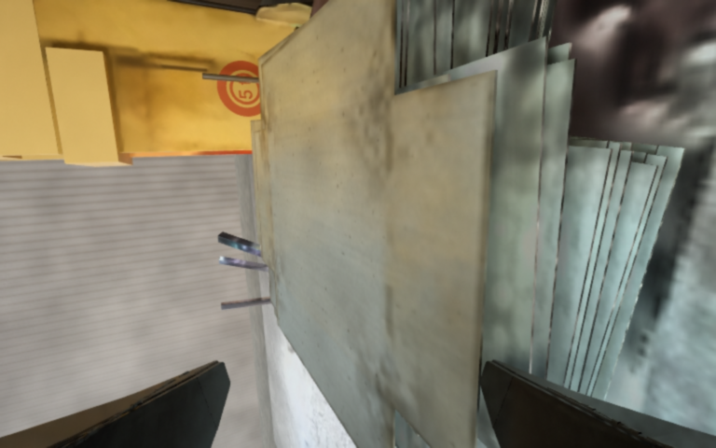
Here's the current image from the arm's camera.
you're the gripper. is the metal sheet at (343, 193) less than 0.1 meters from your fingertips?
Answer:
Yes
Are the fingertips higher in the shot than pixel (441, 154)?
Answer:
No
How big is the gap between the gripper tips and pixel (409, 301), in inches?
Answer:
About 1.1 inches
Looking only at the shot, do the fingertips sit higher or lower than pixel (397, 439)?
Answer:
Higher
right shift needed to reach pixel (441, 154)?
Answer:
Yes
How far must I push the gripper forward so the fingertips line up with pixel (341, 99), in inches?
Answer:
About 3.6 inches
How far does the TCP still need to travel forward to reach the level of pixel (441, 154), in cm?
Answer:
About 2.6 centimeters
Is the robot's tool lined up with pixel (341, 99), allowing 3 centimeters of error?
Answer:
No
